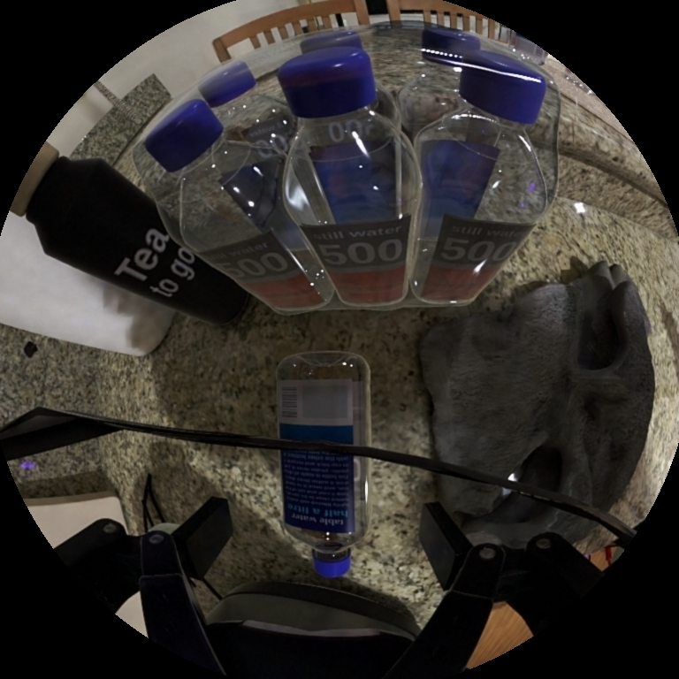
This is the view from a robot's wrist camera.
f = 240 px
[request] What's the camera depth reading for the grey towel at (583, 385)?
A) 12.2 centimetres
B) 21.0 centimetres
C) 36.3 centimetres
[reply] A) 12.2 centimetres
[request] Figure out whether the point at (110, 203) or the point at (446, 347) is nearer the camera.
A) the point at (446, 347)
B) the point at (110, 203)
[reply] B) the point at (110, 203)
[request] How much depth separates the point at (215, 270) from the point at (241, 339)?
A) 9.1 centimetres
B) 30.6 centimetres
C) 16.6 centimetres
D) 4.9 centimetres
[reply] D) 4.9 centimetres
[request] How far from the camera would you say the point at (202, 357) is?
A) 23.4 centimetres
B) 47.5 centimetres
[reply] A) 23.4 centimetres
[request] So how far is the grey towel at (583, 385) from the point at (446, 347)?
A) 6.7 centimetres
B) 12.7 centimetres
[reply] B) 12.7 centimetres
